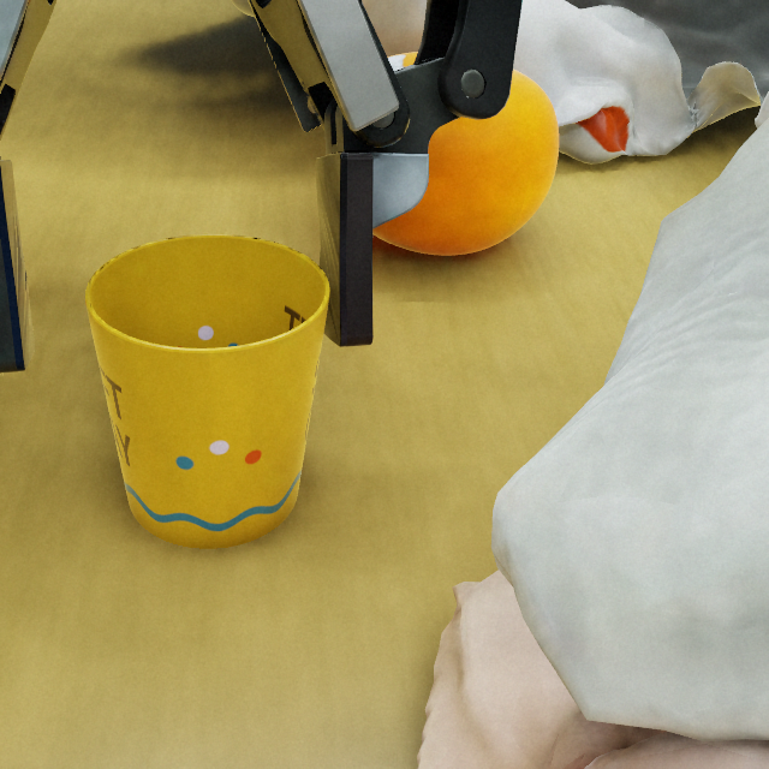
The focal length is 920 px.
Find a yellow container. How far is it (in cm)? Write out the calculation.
Pixel: (225, 337)
Edges: (194, 234), (259, 537)
Size in the image = √((259 - 194)² + (537 - 234)²) = 310 px
Actual size ≈ 6.5 cm
Distance = focal length × actual size / size in the image = 920 × 6.5 / 310 = 19.3 cm
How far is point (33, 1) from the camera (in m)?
0.153
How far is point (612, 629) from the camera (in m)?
0.081
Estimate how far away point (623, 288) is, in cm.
29.6
